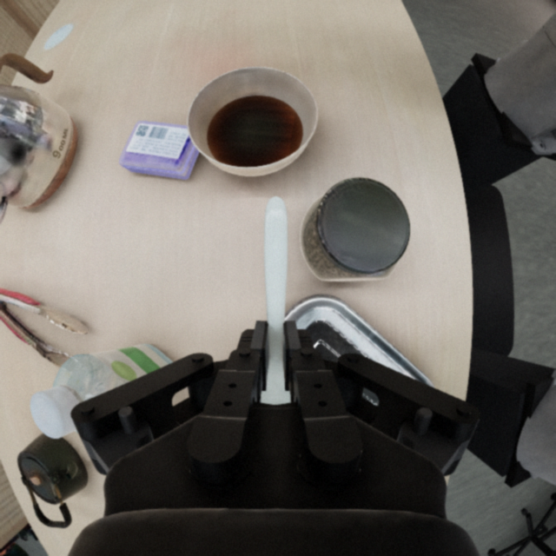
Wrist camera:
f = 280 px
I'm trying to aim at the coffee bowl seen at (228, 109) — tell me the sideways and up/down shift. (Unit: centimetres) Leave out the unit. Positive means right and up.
[-5.1, 18.2]
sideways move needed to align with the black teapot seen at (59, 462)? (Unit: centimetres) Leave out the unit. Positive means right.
-26.6
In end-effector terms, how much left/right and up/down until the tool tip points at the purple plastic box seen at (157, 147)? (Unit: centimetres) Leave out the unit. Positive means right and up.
[-11.9, 14.0]
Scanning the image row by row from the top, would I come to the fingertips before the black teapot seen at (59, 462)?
yes
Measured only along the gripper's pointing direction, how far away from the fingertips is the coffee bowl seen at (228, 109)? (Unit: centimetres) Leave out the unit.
15.2
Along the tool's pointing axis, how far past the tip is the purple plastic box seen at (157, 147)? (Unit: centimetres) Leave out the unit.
13.2
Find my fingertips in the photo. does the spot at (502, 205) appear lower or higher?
higher
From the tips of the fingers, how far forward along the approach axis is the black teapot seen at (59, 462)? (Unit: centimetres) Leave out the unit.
3.1
